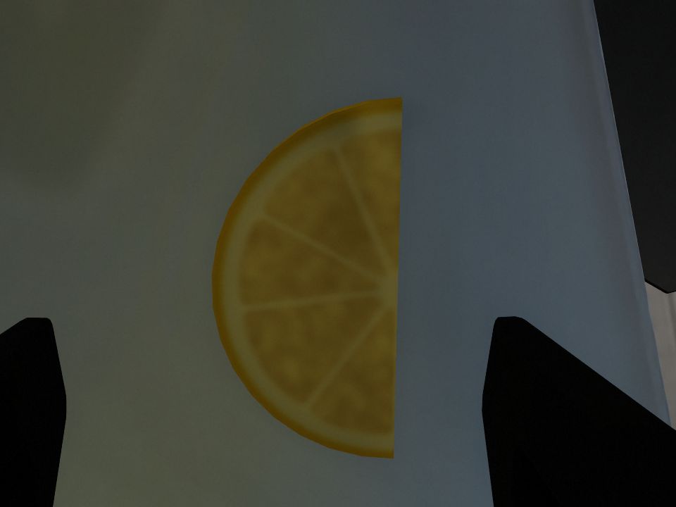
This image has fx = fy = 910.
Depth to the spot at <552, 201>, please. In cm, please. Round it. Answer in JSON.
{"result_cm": 14}
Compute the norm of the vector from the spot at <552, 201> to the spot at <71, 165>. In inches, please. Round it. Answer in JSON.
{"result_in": 3}
